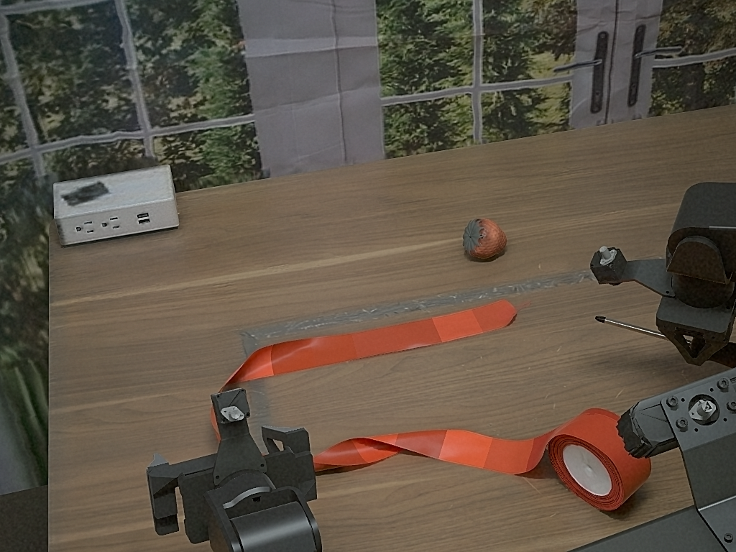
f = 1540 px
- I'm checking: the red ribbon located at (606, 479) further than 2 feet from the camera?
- yep
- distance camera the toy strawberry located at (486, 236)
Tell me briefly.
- About 5.6 feet from the camera.
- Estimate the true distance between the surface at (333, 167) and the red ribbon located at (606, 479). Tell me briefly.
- It's about 2.1 feet.
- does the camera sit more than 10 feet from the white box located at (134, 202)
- nope
